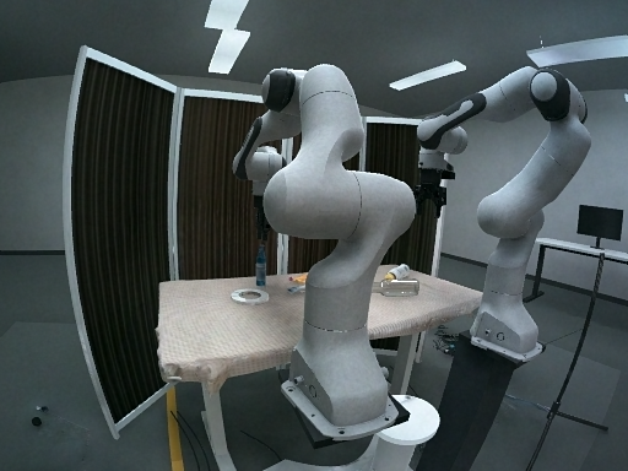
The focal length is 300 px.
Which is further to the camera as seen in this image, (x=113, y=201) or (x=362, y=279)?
(x=113, y=201)

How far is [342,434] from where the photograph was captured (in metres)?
0.370

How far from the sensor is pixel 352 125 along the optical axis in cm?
46.2

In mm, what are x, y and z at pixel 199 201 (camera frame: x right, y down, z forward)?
(-545, -160, 1340)

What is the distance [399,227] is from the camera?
18.12 inches

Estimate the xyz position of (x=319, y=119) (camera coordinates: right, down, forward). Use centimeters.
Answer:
(0.9, -19.0, 46.4)

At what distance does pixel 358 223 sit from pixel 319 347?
7.98 inches

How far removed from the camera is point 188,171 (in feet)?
4.249

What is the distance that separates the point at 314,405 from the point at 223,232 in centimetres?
111.7

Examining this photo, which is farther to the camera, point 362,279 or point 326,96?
point 326,96

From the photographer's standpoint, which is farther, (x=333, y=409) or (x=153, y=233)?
(x=153, y=233)

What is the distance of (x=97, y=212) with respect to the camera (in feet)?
2.827

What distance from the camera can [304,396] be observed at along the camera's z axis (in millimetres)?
457

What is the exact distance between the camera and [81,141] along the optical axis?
2.444ft

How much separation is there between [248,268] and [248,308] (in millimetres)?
621

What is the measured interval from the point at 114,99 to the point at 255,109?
27.84 inches

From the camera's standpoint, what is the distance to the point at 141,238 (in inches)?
43.49
